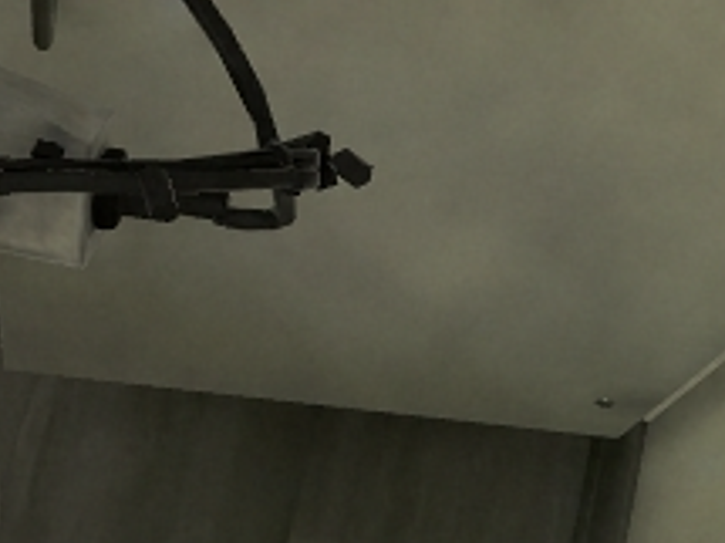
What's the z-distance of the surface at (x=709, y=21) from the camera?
28.2 in

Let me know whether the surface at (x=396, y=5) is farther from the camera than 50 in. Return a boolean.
false

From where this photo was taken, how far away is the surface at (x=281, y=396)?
49.6 in

